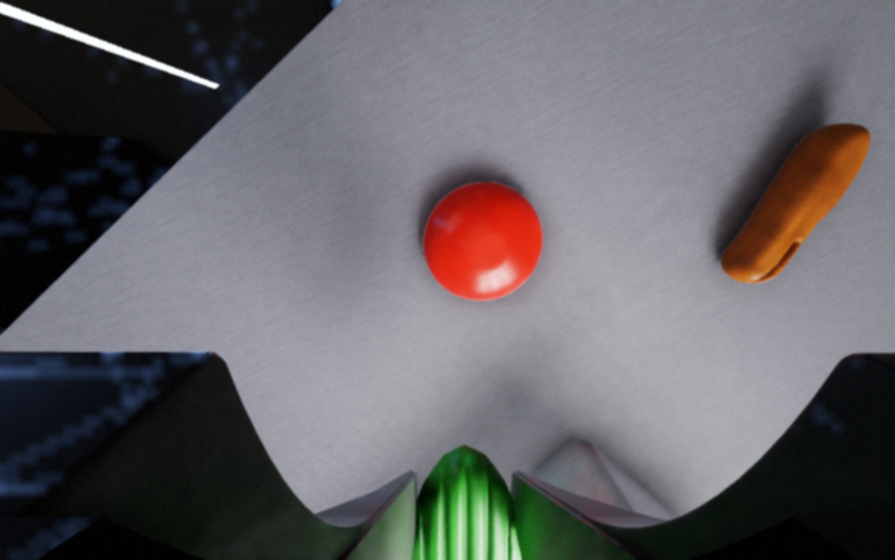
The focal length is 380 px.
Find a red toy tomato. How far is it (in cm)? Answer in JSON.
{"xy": [465, 247], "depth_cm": 15.4}
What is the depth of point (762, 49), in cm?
15.7
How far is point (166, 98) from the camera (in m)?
0.579
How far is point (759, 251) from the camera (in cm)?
16.4
